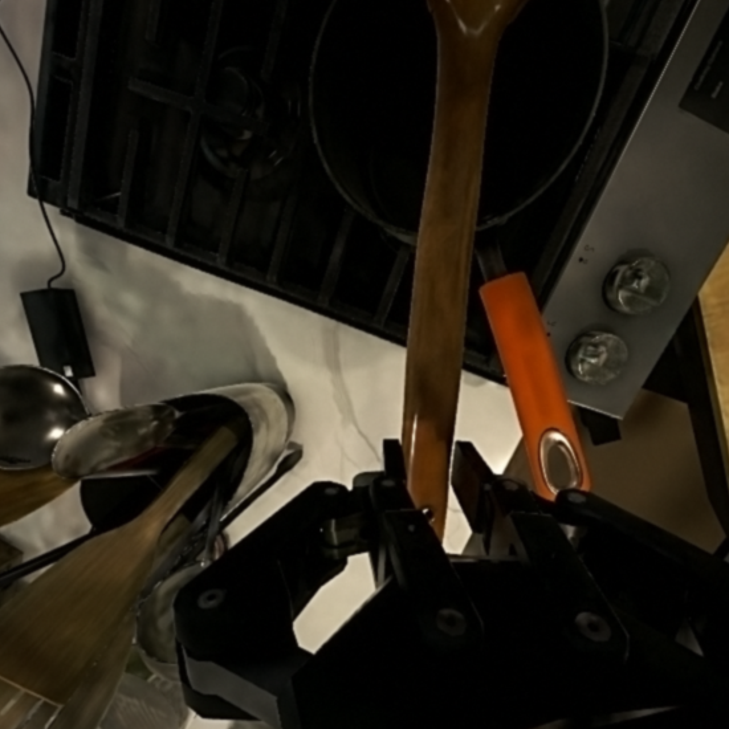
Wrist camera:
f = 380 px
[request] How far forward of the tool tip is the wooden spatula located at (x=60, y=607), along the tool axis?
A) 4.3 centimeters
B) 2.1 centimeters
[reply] B
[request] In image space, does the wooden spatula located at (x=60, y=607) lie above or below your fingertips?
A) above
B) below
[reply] B
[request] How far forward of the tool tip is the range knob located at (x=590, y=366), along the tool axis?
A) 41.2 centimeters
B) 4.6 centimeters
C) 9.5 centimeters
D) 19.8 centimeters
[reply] D
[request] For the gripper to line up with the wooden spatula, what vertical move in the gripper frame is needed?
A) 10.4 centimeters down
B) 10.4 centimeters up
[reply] A
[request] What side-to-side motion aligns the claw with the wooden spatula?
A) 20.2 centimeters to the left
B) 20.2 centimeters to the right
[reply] A
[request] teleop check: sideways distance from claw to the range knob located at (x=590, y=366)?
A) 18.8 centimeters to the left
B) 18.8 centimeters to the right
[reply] B
